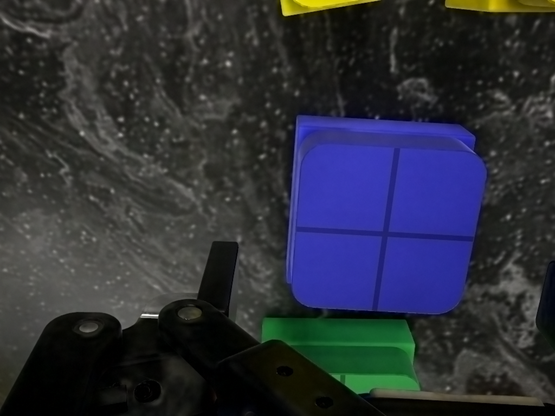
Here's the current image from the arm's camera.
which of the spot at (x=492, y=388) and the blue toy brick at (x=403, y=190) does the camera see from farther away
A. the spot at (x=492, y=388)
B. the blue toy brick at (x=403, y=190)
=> A. the spot at (x=492, y=388)
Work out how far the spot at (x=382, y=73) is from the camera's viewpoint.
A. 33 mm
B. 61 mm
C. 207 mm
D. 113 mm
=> C. 207 mm
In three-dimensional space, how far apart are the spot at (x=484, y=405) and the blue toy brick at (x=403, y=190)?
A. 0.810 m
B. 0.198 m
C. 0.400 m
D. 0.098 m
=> D. 0.098 m
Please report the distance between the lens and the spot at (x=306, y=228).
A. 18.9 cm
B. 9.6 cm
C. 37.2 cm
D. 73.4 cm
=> A. 18.9 cm
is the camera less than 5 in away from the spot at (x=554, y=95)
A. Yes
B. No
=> B. No
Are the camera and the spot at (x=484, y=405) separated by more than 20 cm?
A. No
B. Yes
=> A. No
